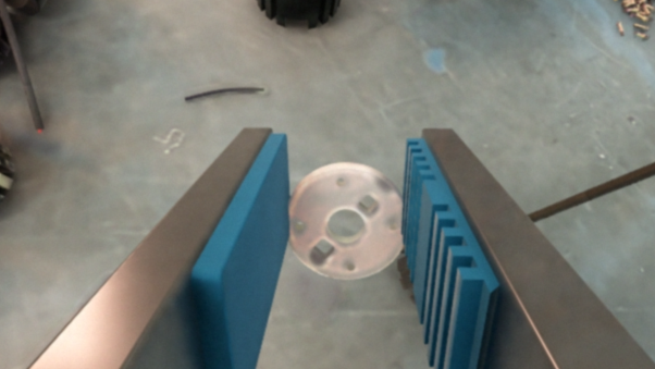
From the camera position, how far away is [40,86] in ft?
0.705

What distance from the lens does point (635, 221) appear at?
23.0 cm

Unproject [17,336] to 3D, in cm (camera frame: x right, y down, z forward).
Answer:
(-13.3, 6.5, 18.1)

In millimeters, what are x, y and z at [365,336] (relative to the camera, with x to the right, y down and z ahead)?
(17, 71, 197)

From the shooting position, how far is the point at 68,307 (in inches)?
7.33

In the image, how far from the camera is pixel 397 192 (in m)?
0.084

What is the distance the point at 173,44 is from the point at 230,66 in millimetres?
33

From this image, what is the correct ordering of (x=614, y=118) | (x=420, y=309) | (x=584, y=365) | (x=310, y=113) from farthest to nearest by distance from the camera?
(x=614, y=118), (x=310, y=113), (x=420, y=309), (x=584, y=365)

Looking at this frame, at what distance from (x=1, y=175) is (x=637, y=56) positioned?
1.169 feet

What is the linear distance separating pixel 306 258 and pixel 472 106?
0.603 ft

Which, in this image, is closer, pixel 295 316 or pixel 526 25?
pixel 295 316

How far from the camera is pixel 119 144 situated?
8.29 inches

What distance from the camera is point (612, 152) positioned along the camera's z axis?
24.1cm

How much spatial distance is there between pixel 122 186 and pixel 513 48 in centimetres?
23.2

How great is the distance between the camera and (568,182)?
9.15 inches

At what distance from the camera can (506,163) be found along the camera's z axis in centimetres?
23.2

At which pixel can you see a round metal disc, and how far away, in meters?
[312, 189], 0.084 meters
